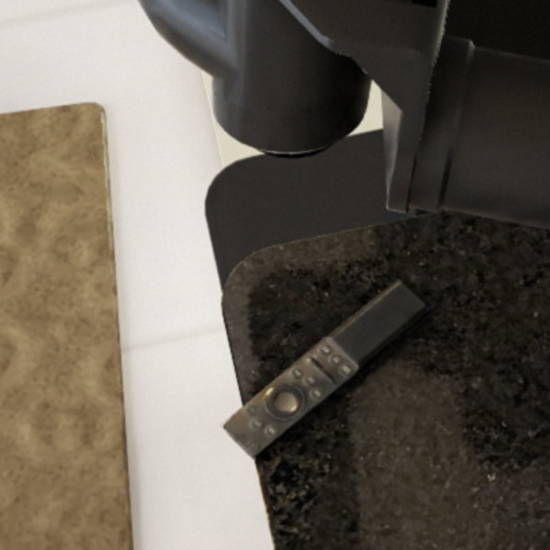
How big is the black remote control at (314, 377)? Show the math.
Real span ≈ 16.2 cm
Edge pixels: (237, 443), (414, 293)
Apparent span = √((414 - 237)² + (443 - 293)²) = 232 px
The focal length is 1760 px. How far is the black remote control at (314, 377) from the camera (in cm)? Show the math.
Depth = focal length · real span / apparent span = 1760 · 16.2 / 232 = 122.9 cm
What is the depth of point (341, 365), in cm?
118.3
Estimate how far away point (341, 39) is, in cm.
72.1
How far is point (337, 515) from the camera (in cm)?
114.0
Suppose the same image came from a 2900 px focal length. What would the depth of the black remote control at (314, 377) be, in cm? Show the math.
Depth = focal length · real span / apparent span = 2900 · 16.2 / 232 = 202.5 cm
